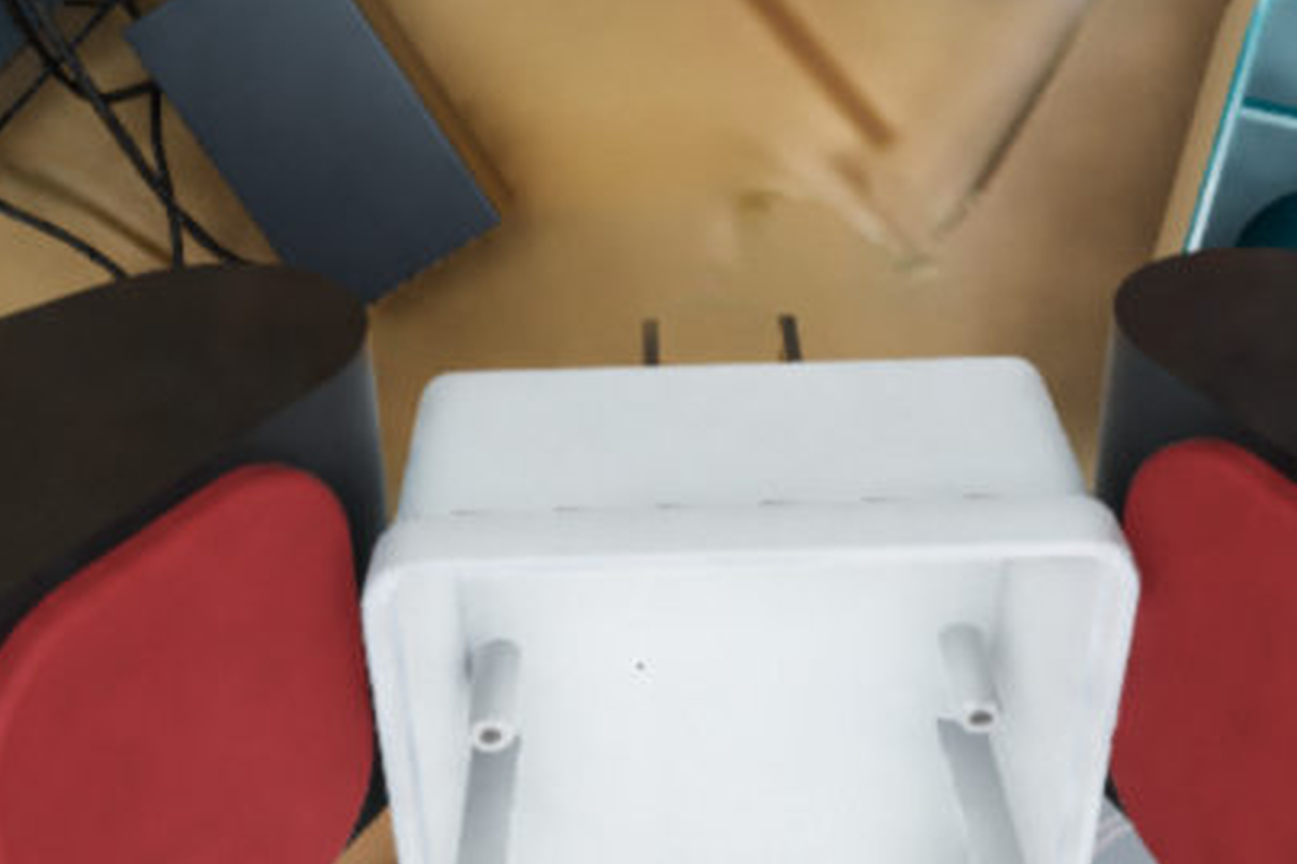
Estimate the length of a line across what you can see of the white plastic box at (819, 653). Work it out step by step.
Actual size ~ 5.3 cm
Opposite edges: (365, 653), (1129, 653)
Size in pixels = 1129 - 365 = 764 px
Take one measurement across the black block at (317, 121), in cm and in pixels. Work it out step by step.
Actual size ~ 3.1 cm
Opposite edges: (227, 182), (419, 53)
Size in pixels = sqrt((419 - 227)**2 + (182 - 53)**2) = 231 px
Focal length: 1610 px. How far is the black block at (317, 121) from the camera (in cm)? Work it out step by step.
Depth = focal length * actual size / size in pixels = 1610 * 3.1 / 231 = 21.6 cm
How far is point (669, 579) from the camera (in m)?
0.14
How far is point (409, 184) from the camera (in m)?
0.21
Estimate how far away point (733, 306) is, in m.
0.23
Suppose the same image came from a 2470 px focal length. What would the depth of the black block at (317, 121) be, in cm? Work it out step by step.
Depth = focal length * actual size / size in pixels = 2470 * 3.1 / 231 = 33.1 cm
